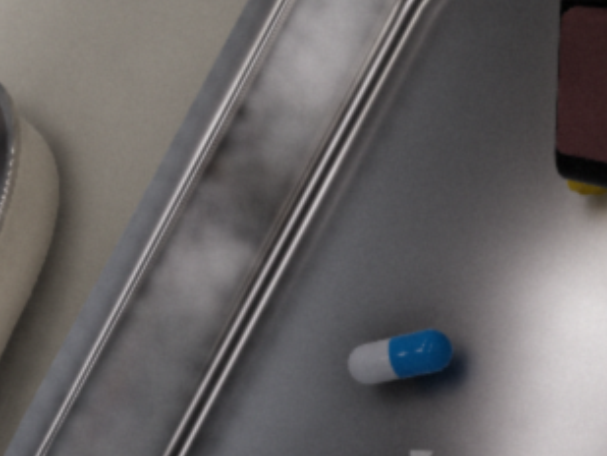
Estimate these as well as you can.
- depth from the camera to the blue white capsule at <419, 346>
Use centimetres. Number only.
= 14.2
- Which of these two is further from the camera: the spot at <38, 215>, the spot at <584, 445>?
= spot at <38, 215>
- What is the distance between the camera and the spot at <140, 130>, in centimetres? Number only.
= 22.6
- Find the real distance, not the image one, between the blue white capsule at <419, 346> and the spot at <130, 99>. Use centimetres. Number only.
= 12.9
